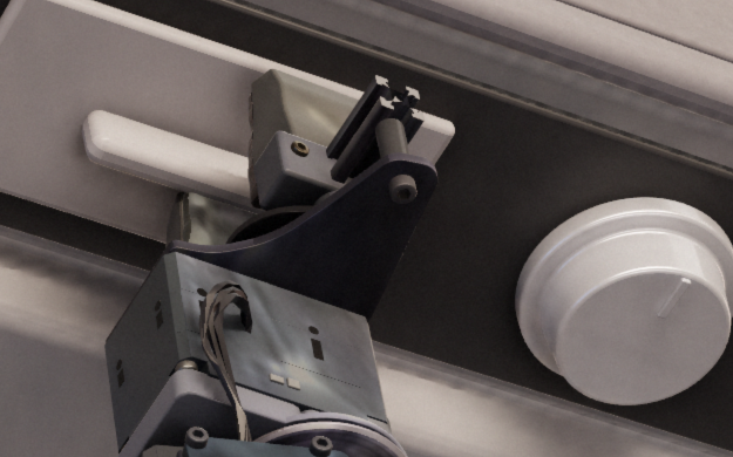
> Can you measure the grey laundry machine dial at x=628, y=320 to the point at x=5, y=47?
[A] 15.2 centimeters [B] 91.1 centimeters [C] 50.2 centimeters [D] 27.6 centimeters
[A]
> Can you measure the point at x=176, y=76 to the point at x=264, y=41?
2.0 centimeters
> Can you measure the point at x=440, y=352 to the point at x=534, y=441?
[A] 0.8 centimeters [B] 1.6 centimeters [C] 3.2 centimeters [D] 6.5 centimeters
[C]
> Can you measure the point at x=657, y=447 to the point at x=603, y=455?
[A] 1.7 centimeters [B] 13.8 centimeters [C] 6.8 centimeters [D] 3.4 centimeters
[A]
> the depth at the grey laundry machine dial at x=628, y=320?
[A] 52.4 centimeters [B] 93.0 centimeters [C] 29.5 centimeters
[B]
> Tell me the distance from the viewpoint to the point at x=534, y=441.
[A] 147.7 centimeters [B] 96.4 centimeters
[B]
